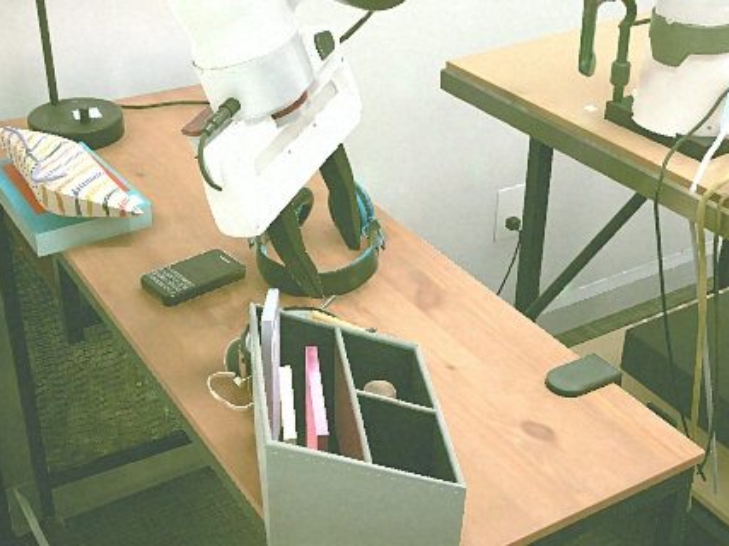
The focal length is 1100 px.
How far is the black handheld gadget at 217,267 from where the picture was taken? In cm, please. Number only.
114
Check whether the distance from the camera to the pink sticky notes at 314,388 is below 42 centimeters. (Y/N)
N
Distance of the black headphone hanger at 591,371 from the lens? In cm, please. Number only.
101
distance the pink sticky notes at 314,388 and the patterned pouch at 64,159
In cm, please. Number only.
57
